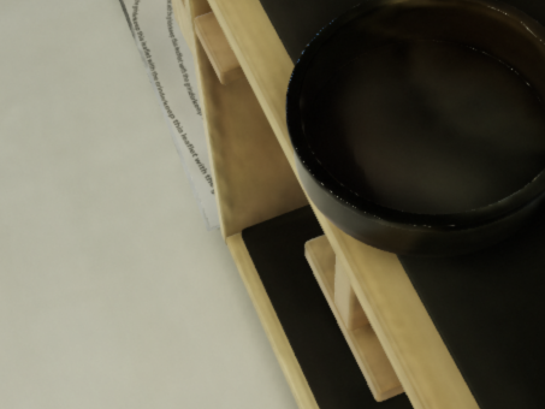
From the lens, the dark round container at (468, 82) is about 26.3 centimeters away.
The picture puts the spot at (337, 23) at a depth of 25.6 centimeters.
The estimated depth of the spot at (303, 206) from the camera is 46.5 centimeters.
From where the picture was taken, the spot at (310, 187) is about 24.4 centimeters away.
